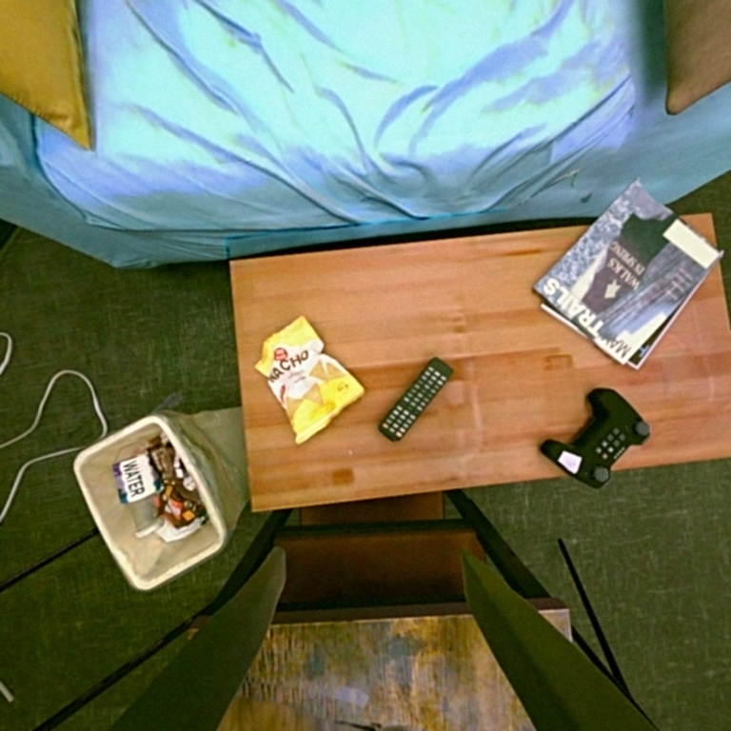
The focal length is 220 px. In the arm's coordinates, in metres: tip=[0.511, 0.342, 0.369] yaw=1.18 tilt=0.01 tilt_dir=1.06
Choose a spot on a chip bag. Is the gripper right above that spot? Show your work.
Chip bag: at (316, 401)
Spot straight below the gripper: (365, 421)
Offset right in the picture ~ -0.083 m
Offset up in the picture ~ 0.039 m
Picture right, in the arm's axes = (cos(yaw), sin(yaw)) = (cos(1.18), sin(1.18)) = (0.381, 0.925)
Picture up, in the arm's axes = (-sin(yaw), cos(yaw)) = (-0.925, 0.381)
Move = offset right * picture right + offset up * picture up = -0.083 * (0.381, 0.925) + 0.039 * (-0.925, 0.381) = (-0.068, -0.062) m
New position = tip + move = (0.511, 0.342) + (-0.068, -0.062) = (0.443, 0.280) m
Distance to move = sqrt((-0.068)**2 + (-0.062)**2) = 0.092 m
Lined up (within 0.02 m)? 0.092 >= 0.02, so no
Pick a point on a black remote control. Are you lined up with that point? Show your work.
Black remote control: at (418, 391)
Spot straight below the gripper: (365, 421)
Offset right in the picture ~ 0.091 m
Offset up in the picture ~ 0.055 m
Picture right, in the arm's axes = (cos(yaw), sin(yaw)) = (cos(1.18), sin(1.18)) = (0.381, 0.925)
Picture up, in the arm's axes = (-sin(yaw), cos(yaw)) = (-0.925, 0.381)
Move = offset right * picture right + offset up * picture up = 0.091 * (0.381, 0.925) + 0.055 * (-0.925, 0.381) = (-0.016, 0.105) m
New position = tip + move = (0.511, 0.342) + (-0.016, 0.105) = (0.495, 0.447) m
Distance to move = sqrt((-0.016)**2 + 0.105**2) = 0.106 m
Lined up (within 0.02 m)? 0.106 >= 0.02, so no
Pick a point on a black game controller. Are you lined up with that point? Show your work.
Black game controller: at (583, 462)
Spot straight below the gripper: (365, 421)
Offset right in the picture ~ 0.353 m
Offset up in the picture ~ -0.057 m
Picture right, in the arm's axes = (cos(yaw), sin(yaw)) = (cos(1.18), sin(1.18)) = (0.381, 0.925)
Picture up, in the arm's axes = (-sin(yaw), cos(yaw)) = (-0.925, 0.381)
Move = offset right * picture right + offset up * picture up = 0.353 * (0.381, 0.925) + (-0.057) * (-0.925, 0.381) = (0.187, 0.305) m
New position = tip + move = (0.511, 0.342) + (0.187, 0.305) = (0.698, 0.647) m
Distance to move = sqrt(0.187**2 + 0.305**2) = 0.358 m
Lined up (within 0.02 m)? 0.358 >= 0.02, so no
